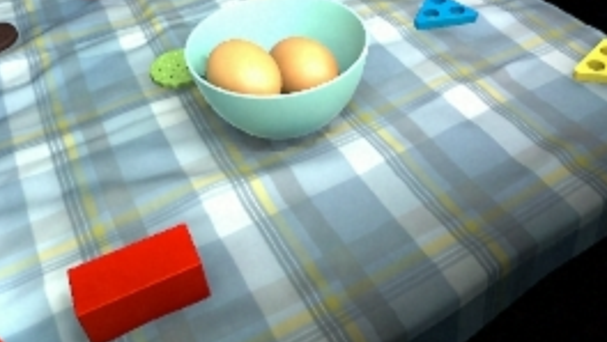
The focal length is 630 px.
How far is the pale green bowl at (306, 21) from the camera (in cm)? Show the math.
Physical size: about 11.7 cm
Opposite edges: (207, 100), (363, 22)
Apparent size = sqrt((363 - 207)^2 + (100 - 22)^2) = 174 px
Distance from the camera = focal length * physical size / apparent size = 630 * 11.7 / 174 = 42.4 cm
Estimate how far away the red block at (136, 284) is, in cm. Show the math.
Physical size: about 3.8 cm
Opposite edges: (122, 248), (151, 321)
Apparent size = sqrt((151 - 122)^2 + (321 - 248)^2) = 79 px
Distance from the camera = focal length * physical size / apparent size = 630 * 3.8 / 79 = 30.3 cm
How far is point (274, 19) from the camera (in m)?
0.457
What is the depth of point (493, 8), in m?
0.526
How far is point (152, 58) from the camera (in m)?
0.495
